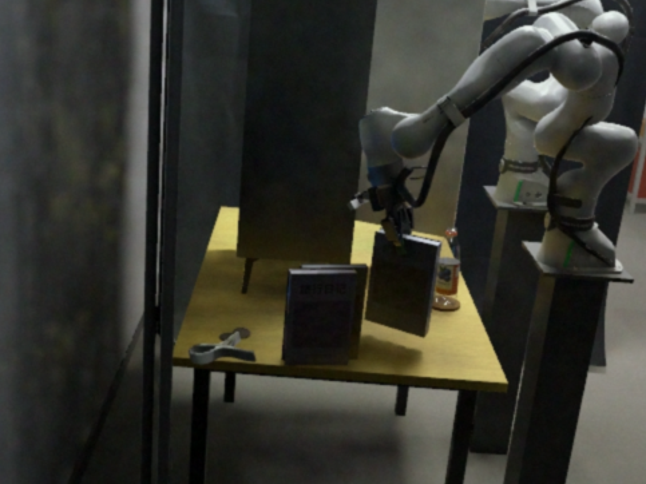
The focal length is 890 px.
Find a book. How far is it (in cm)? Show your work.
Pixel: (411, 280)
Edges: (394, 328), (409, 234)
Apparent size = sqrt((409 - 394)**2 + (328 - 234)**2) = 95 px
Physical size ~ 25.0 cm
Distance from the camera = focal length * physical size / apparent size = 890 * 25.0 / 95 = 234.2 cm
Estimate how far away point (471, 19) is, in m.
2.490
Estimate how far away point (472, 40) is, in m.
2.505
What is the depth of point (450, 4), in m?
2.501
